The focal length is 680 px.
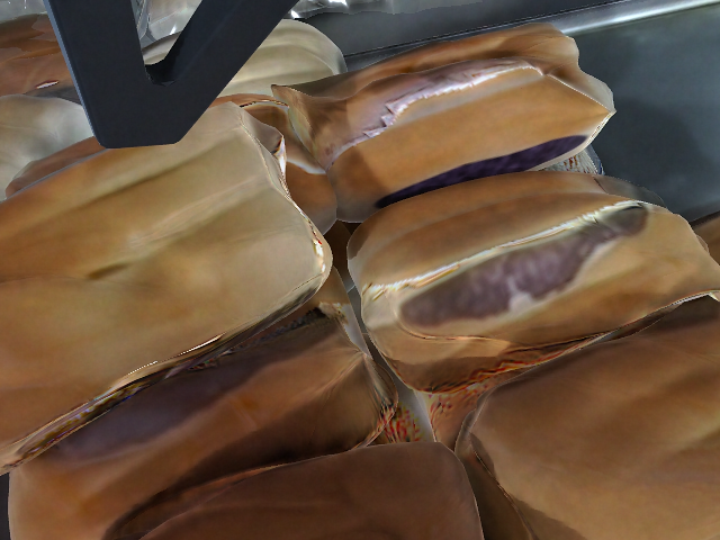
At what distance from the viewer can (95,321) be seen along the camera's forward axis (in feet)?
0.516

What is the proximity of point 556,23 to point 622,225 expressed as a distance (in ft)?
0.703

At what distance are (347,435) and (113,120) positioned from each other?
111 mm

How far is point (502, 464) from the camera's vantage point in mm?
157

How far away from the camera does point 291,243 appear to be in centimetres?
17.1

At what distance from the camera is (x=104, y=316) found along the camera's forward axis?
6.23 inches

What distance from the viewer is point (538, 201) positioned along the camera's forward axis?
0.203m

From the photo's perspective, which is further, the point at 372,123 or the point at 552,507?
the point at 372,123

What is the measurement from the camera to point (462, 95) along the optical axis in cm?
21.8

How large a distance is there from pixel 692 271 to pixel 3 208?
0.190m

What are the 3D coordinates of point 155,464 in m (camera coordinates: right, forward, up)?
(-0.053, 0.174, -0.050)

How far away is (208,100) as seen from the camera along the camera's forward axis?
11.5 centimetres

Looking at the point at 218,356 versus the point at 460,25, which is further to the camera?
the point at 460,25

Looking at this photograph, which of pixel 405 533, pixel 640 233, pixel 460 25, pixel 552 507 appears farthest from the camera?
pixel 460 25

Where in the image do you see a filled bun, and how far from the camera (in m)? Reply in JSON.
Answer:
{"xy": [461, 308], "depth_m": 0.183}

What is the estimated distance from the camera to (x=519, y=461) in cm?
15.5

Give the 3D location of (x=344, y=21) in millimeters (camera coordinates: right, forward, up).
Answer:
(-9, 401, 147)

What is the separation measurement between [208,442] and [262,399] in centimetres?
1.7
